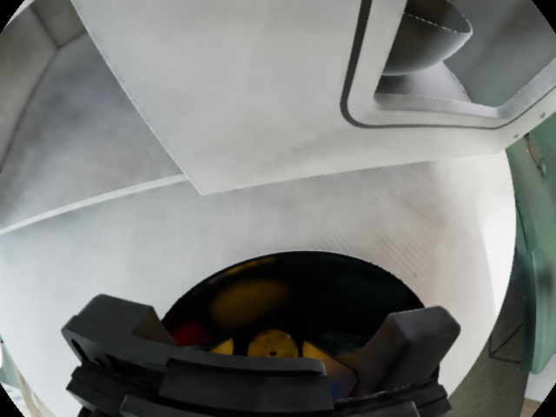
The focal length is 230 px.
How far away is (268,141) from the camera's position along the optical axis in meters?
0.079

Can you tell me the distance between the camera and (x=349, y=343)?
0.119 m

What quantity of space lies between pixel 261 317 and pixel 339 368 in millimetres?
93

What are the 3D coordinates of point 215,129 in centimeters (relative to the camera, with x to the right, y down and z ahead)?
(-2.0, -2.5, 6.6)

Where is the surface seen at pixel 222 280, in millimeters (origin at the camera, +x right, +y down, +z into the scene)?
(-30, 39, 115)

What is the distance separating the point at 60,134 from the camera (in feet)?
0.374

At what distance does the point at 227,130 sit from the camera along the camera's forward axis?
0.068m

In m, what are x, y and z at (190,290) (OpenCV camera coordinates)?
(-0.042, 0.040, 0.099)

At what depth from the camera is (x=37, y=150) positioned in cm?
11.0

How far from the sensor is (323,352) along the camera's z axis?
93 mm

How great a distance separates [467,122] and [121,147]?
195mm

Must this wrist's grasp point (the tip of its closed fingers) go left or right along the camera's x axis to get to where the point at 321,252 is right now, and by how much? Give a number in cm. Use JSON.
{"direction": "right", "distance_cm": 2.8}

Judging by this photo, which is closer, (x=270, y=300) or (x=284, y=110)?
(x=284, y=110)

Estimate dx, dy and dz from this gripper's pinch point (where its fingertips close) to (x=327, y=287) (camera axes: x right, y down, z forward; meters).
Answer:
(0.041, -0.041, 0.007)

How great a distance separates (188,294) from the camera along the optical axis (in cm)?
9.8

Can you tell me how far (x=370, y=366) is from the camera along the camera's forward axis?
1.99 inches

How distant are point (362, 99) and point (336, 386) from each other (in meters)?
0.107

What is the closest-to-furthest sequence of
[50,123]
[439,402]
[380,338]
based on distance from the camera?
1. [439,402]
2. [380,338]
3. [50,123]

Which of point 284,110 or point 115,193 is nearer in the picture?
point 284,110

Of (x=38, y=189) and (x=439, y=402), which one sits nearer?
(x=439, y=402)

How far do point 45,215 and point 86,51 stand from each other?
202 millimetres

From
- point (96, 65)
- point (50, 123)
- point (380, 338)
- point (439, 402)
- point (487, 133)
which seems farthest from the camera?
point (96, 65)

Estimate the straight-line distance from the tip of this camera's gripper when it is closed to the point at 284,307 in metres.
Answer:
0.030

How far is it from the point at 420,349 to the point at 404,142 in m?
0.093

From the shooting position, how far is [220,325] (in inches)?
5.56

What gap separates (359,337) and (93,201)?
7.71 inches
